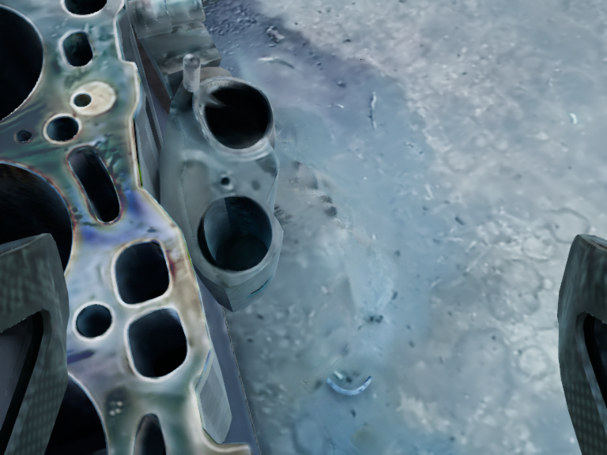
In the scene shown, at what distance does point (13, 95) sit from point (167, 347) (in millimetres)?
180

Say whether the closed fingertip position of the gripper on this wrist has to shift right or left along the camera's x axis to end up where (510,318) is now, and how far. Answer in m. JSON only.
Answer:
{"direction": "right", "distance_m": 0.159}

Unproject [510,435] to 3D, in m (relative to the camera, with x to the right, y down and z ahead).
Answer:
(0.146, 0.147, 0.439)

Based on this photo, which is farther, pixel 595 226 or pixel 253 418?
pixel 595 226

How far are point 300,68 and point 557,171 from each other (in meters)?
0.251

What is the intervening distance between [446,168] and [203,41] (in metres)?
0.280

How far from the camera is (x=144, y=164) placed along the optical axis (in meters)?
0.283

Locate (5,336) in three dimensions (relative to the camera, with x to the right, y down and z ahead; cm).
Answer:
(-4.1, 1.5, 8.5)

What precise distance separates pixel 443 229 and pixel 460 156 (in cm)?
7.7

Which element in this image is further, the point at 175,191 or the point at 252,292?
the point at 252,292

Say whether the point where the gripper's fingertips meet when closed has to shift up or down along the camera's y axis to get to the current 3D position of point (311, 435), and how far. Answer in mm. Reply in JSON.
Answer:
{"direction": "down", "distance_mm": 138}

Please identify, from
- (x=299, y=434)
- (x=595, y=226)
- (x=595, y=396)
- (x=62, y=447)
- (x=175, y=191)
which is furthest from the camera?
(x=595, y=226)

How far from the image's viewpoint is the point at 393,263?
498 millimetres

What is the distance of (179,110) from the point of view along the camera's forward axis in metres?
0.319

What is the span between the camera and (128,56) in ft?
1.009

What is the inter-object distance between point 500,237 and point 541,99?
158 mm

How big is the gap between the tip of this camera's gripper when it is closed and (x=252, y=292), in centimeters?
24.3

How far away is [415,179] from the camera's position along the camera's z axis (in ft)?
1.758

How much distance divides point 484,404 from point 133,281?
0.300 meters

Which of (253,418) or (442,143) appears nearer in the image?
(253,418)

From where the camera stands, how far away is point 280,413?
1.444 feet

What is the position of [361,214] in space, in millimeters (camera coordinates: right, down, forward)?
(48, -11, 518)

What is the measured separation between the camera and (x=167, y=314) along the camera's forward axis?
22.6 centimetres

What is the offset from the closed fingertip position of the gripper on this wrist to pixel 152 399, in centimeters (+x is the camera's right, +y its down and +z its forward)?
(-5.1, 4.9, 11.3)

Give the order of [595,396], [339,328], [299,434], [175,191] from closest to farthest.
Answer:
[595,396], [175,191], [299,434], [339,328]

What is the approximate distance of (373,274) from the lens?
493 millimetres

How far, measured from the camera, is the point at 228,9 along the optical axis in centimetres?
62.2
